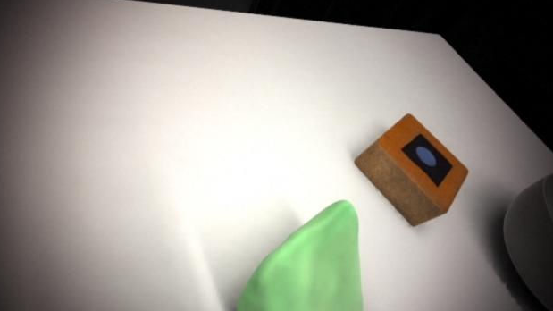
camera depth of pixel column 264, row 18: 14.8 in
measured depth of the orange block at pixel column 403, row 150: 10.4 in
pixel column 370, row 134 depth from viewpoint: 12.7 in
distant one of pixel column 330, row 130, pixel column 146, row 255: pixel column 330, row 130
